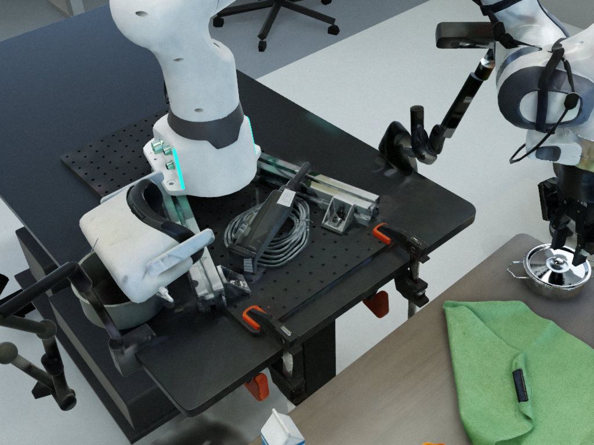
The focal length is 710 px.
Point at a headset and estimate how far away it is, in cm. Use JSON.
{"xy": [128, 216], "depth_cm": 98.1}
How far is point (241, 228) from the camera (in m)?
1.092
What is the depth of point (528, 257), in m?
1.094
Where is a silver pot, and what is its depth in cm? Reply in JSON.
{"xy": [550, 294], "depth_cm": 105.9}
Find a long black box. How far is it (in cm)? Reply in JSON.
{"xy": [268, 214], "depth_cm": 110.6}
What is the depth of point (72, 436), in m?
1.760
